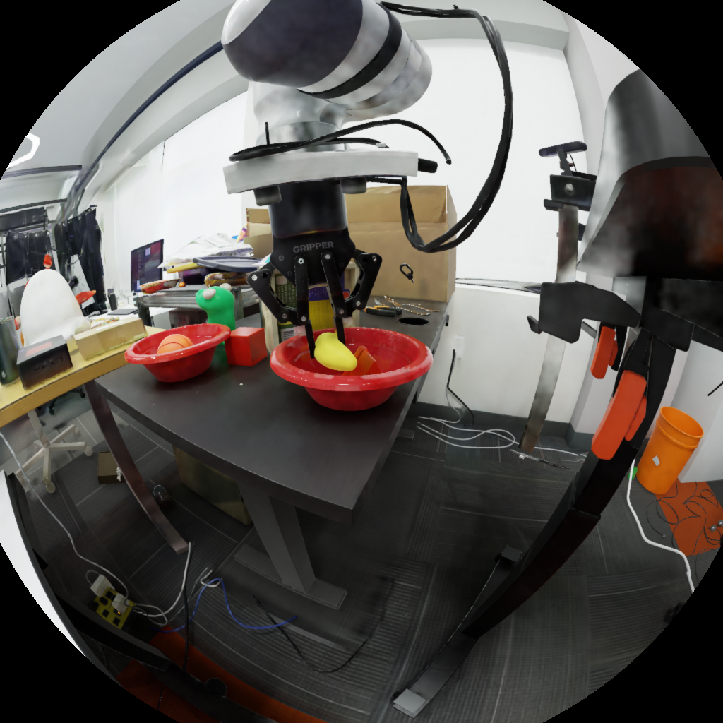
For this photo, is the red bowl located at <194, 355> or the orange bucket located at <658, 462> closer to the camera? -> The red bowl
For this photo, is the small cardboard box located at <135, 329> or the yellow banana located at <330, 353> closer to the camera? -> The yellow banana
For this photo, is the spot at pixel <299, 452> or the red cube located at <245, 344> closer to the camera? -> The spot at pixel <299, 452>
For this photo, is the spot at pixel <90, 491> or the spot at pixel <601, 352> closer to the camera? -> The spot at pixel <601, 352>
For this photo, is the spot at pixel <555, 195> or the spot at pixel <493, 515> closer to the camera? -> The spot at pixel <555, 195>
